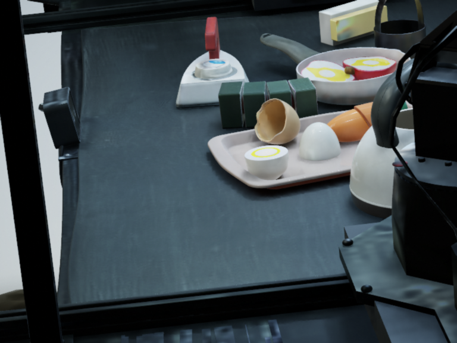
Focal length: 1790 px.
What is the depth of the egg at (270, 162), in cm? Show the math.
Real span ~ 3.8 cm
Edges: (245, 162), (288, 162)
Span in pixels = 288 - 245 = 43 px
Depth = focal length * real span / span in pixels = 1790 * 3.8 / 43 = 158.2 cm
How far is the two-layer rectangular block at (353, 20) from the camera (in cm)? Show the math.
Real span ~ 2.7 cm
Edges: (351, 12), (358, 35)
Span in pixels = sqrt((358 - 351)**2 + (35 - 12)**2) = 24 px
Depth = focal length * real span / span in pixels = 1790 * 2.7 / 24 = 201.4 cm
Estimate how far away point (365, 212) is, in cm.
152.1
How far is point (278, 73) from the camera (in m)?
1.910
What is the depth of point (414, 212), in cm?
126.4
